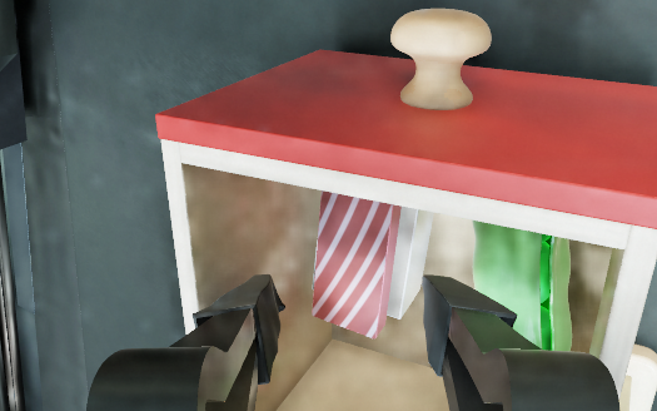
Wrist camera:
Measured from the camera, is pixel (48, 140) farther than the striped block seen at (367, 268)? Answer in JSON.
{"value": true}
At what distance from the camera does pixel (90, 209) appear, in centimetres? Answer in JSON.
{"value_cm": 33.1}
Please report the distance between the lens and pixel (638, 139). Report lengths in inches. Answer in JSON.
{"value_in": 5.4}
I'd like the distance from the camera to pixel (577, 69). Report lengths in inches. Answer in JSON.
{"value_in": 7.8}
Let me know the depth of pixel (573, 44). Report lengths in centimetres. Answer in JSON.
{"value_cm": 19.7}
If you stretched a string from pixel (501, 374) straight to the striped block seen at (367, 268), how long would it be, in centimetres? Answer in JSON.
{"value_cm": 9.2}
